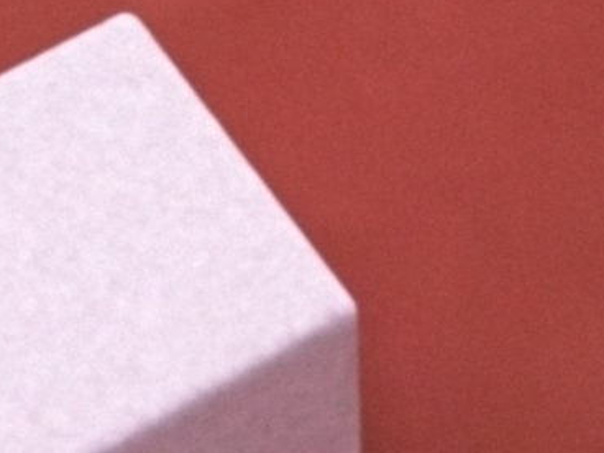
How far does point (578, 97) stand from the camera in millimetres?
408

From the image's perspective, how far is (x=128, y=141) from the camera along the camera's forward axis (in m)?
0.335

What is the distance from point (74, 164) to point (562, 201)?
96 mm

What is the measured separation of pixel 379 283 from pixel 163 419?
0.084 m

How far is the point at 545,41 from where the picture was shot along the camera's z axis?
1.361 ft

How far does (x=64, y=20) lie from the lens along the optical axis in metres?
0.420

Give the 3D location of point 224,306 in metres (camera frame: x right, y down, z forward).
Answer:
(-0.010, 0.010, 0.320)

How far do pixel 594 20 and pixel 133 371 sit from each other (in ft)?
0.439

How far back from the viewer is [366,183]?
400 millimetres

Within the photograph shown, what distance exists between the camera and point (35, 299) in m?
0.322

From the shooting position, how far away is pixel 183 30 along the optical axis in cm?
41.8

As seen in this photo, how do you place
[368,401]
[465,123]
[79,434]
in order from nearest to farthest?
[79,434] < [368,401] < [465,123]

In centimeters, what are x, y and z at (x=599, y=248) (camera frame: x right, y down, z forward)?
(4.6, 0.3, 39.2)

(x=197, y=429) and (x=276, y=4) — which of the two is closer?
(x=197, y=429)

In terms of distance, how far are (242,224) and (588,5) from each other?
0.113 meters

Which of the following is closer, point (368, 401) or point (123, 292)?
point (123, 292)

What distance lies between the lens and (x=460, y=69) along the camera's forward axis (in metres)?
0.412
